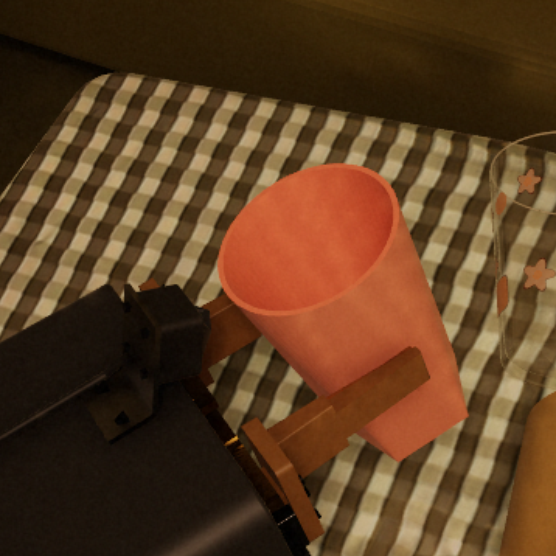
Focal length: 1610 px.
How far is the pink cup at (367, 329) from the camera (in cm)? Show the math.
Real size ≈ 11.1 cm
Edge pixels: (271, 184), (439, 436)
Size in the image = √((439 − 271)² + (436 − 184)²) = 303 px
Distance from the camera = focal length × real size / size in the image = 1610 × 11.1 / 303 = 59.0 cm
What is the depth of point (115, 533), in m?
0.500
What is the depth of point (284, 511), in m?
0.519
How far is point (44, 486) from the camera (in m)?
0.523
